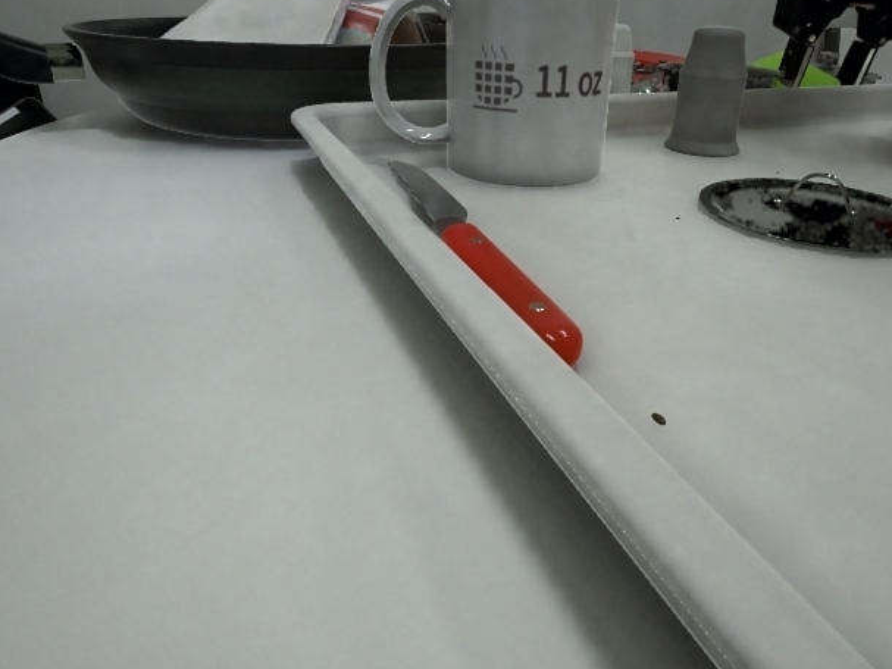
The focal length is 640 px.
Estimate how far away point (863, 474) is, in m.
0.126
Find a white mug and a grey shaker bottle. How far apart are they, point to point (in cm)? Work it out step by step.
White mug: at (537, 111), depth ~ 28.8 cm
Grey shaker bottle: at (719, 74), depth ~ 36.0 cm
Gap across the image ~ 11.4 cm
Depth gap = 36.0 - 28.8 = 7.2 cm
Straight-line distance = sqrt(gap across the image**2 + depth gap**2) = sqrt(11.4**2 + 7.2**2) = 13.5 cm
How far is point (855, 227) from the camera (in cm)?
26.0
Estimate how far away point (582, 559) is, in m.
0.111
